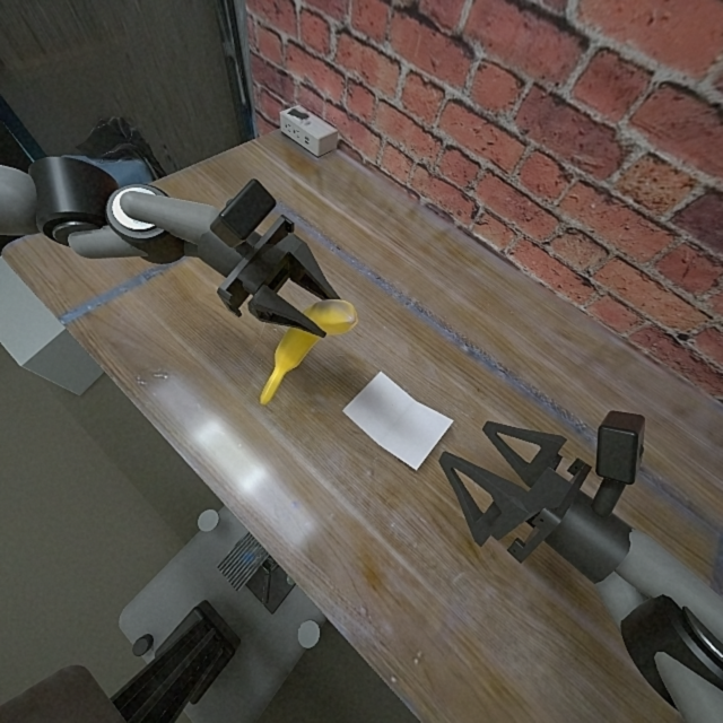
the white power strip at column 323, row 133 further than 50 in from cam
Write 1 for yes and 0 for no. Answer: 0
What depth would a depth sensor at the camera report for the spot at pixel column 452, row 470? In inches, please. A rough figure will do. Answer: The distance between the camera and the spot at pixel column 452, row 470 comes out to 12 in.
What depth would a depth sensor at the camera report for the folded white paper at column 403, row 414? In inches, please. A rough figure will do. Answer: The camera is separated from the folded white paper at column 403, row 414 by 21 in.
